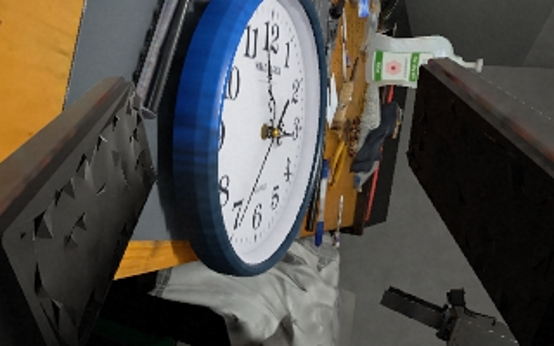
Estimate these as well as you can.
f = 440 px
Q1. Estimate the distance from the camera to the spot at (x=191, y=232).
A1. ~0.300 meters.

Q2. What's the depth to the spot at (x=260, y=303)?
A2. ~0.810 meters.

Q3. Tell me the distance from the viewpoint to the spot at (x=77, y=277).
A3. ~0.056 meters.

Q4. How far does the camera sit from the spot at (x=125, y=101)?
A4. ~0.080 meters.

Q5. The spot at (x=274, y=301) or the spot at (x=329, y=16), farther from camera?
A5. The spot at (x=274, y=301).

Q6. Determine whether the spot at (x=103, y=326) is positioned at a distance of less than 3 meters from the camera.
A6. Yes.

